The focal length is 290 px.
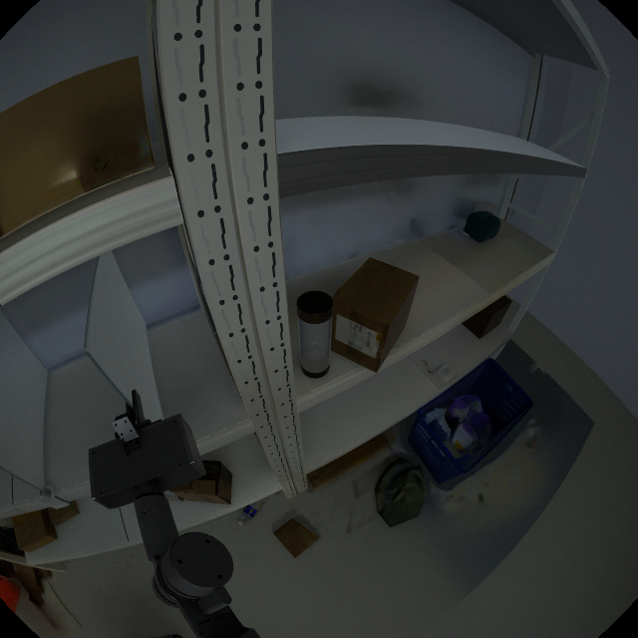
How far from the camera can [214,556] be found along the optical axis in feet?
0.588

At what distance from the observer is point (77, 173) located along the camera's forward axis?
8.31 inches

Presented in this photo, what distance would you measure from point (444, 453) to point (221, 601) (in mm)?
1158

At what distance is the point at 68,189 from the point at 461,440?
1.546m

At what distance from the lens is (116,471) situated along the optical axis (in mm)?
281

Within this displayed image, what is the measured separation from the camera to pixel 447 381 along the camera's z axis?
52.09 inches

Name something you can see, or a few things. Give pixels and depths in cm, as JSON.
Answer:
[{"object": "flat panel", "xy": [108, 334], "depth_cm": 38.7}, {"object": "parcel", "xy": [372, 319], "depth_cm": 55.9}, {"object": "green bag", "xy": [393, 496], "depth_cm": 114.3}, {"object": "carton", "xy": [101, 130], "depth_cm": 19.9}]

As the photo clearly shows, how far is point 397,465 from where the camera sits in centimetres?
125.4

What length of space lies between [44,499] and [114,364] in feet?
1.502

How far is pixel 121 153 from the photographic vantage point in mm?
228

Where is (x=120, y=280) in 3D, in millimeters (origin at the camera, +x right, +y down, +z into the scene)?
(-469, -90, 574)

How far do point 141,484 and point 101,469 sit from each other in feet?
0.245

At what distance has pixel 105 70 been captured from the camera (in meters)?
0.158

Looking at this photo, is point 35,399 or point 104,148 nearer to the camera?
point 104,148

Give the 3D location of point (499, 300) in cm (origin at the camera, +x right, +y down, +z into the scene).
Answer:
(106.0, -10.8, 148.3)

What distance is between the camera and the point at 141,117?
21.6 centimetres

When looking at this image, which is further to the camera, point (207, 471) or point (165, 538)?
point (207, 471)
